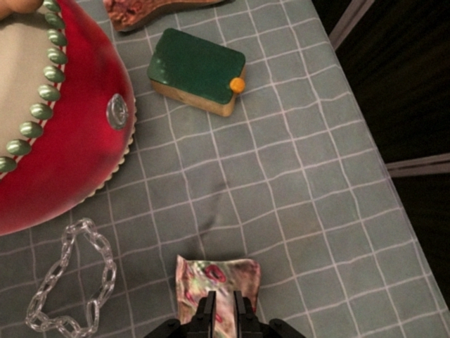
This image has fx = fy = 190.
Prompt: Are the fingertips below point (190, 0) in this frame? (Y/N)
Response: Y.

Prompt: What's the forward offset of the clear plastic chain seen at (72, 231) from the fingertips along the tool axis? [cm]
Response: ~4.1 cm.

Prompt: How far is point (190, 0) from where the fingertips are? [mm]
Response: ~358 mm.

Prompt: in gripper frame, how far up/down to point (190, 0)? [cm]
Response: Up: 35.3 cm.

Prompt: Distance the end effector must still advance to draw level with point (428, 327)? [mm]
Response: ~55 mm.

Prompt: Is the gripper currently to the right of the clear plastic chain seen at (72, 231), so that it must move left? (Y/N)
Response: Y.

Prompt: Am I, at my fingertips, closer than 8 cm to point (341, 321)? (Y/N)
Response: N.

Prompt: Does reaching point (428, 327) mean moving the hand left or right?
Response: Right.

